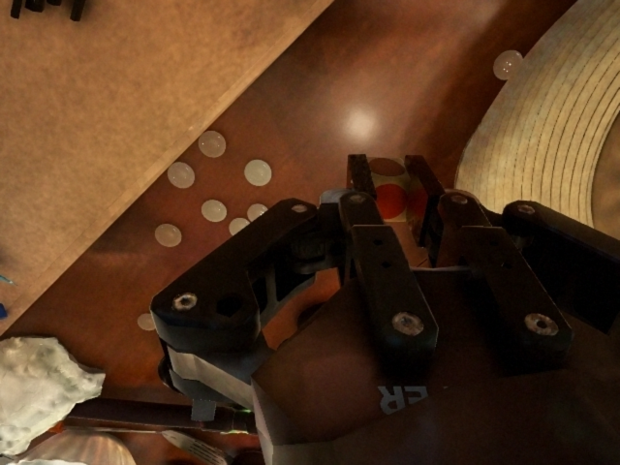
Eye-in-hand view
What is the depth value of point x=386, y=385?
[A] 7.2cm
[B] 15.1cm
A

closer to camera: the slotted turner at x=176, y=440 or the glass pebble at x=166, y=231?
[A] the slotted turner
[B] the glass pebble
B

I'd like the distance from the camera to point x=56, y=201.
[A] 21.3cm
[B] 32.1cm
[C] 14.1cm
B

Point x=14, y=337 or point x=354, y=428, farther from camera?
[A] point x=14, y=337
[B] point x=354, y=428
A

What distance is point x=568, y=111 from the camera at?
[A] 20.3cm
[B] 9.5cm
A

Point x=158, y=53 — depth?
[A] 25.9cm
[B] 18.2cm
A

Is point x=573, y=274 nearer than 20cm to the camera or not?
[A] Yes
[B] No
A

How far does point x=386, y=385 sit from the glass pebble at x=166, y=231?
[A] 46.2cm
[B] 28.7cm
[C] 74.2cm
B

